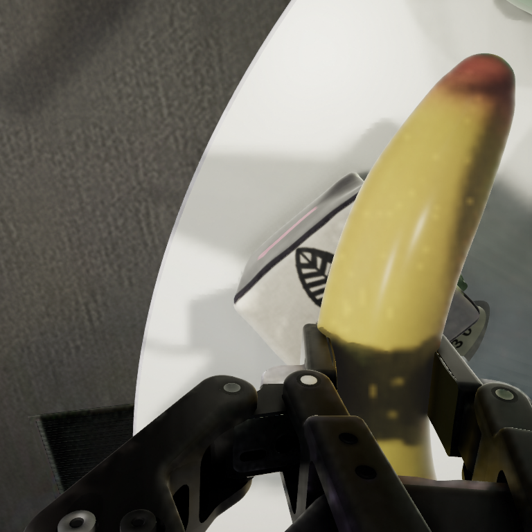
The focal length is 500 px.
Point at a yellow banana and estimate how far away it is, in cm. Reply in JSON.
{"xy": [371, 335], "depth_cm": 14.0}
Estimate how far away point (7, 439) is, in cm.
121.4
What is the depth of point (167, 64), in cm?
95.3
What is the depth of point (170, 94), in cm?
96.9
